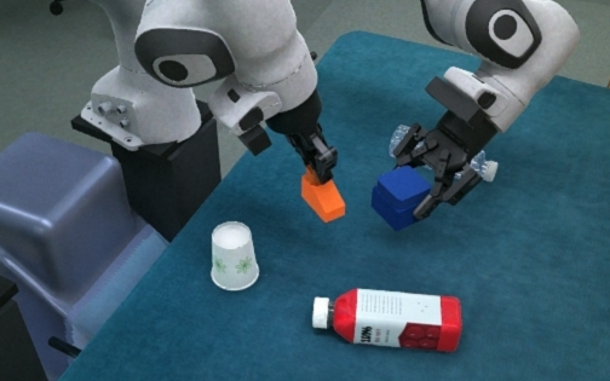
Based on this photo, what's the distance between the red bottle seen at (377, 310) and the surface at (218, 282)?
a: 9.5 in b: 16.9 in
a
I need the actual distance from the orange toy block seen at (332, 208) to the blue toy block seen at (391, 195), not the on-screen one.
a: 3.7 in b: 1.7 in
a
What distance separates the surface at (448, 335) from the surface at (300, 142)?
a: 12.3 in b: 19.9 in c: 32.2 in d: 7.6 in
a
Say the depth of the orange toy block seen at (332, 208).
a: 75.7 in b: 37.9 in c: 19.0 in d: 9.5 in
b
What's the depth of the blue toy block seen at (391, 195) in this frame?
a: 39.3 in b: 4.4 in c: 9.1 in d: 18.9 in
a
How much further from the camera does the surface at (111, 220) appear to be than the red bottle seen at (377, 310)?
a: 22.2 in b: 41.5 in c: 11.9 in d: 6.3 in
c
